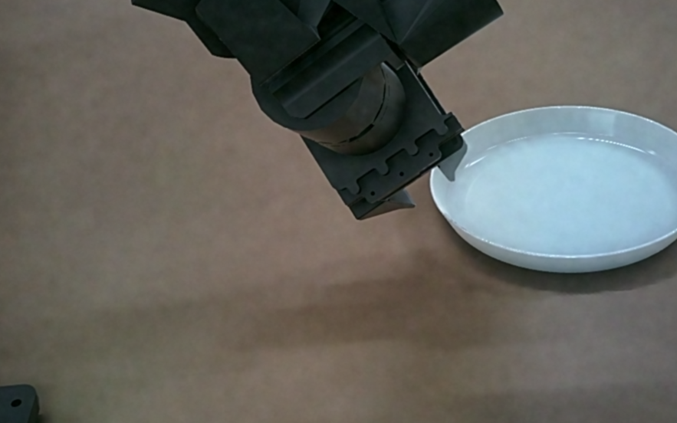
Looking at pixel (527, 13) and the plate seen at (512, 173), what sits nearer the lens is the plate seen at (512, 173).
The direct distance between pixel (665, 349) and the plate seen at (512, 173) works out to 0.20 metres.
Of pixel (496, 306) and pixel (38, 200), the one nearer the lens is pixel (496, 306).
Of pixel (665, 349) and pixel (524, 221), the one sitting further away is pixel (524, 221).
